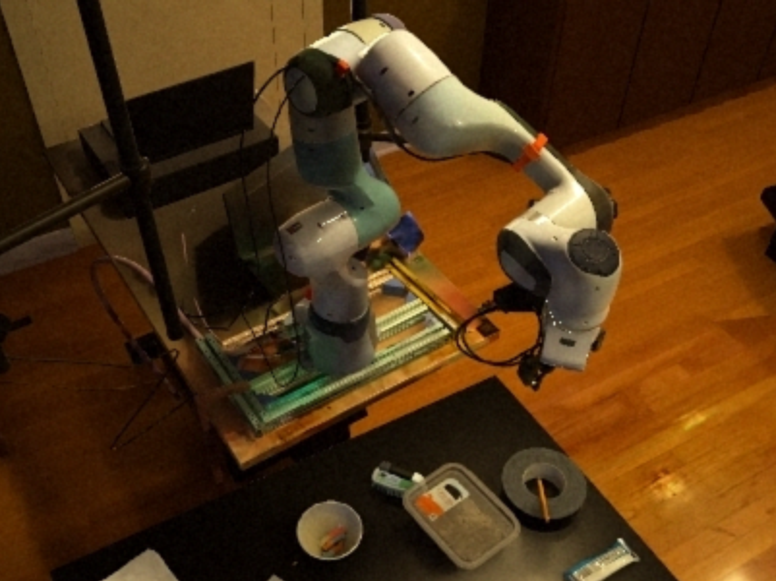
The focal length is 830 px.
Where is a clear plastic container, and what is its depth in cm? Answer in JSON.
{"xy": [465, 525], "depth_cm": 145.6}
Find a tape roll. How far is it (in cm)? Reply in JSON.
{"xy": [519, 498], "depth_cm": 151.6}
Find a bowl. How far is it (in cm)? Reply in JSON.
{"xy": [333, 516], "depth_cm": 150.7}
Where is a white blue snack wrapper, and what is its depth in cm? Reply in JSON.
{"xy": [614, 562], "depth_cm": 145.9}
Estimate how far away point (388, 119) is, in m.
1.19
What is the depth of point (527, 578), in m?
1.46
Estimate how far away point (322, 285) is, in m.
1.52
